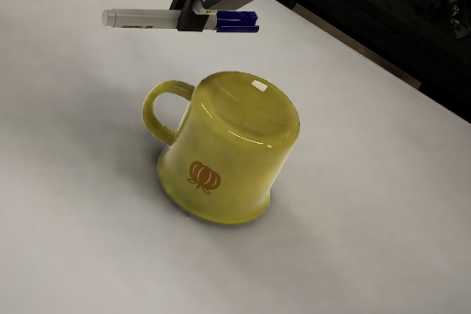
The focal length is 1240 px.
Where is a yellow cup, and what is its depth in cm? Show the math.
Position in the image: (244, 118)
Endpoints: (213, 73), (238, 224)
Size in the image = √((238 - 213)² + (224 - 73)²) = 153 px
True size ≈ 12.2 cm
Depth = focal length × true size / size in the image = 1240 × 12.2 / 153 = 98.9 cm
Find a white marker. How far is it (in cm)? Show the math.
Position in the image: (138, 15)
Endpoints: (101, 17), (177, 19)
Size in the image = √((177 - 101)² + (19 - 17)²) = 76 px
True size ≈ 6.0 cm
Depth = focal length × true size / size in the image = 1240 × 6.0 / 76 = 97.9 cm
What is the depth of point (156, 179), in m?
0.999
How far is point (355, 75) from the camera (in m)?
1.184
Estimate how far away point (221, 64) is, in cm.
113.1
